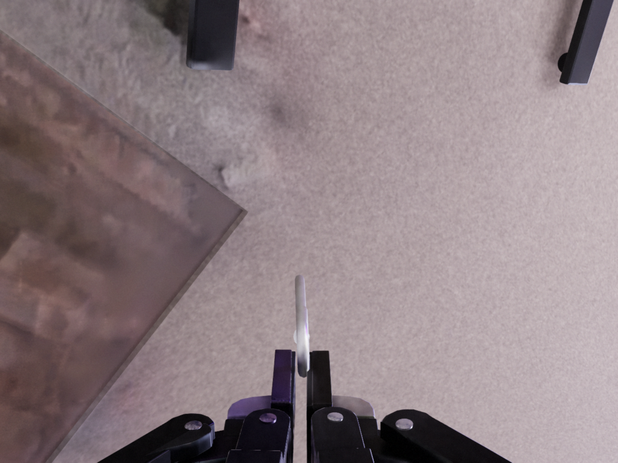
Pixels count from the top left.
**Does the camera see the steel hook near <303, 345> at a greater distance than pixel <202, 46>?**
no

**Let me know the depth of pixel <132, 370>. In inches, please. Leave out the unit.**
51.1

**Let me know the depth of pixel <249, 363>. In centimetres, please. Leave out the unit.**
145.5

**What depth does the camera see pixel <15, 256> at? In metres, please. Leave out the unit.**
1.089

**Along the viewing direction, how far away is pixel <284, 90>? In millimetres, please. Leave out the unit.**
1211

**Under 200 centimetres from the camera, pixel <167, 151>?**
yes

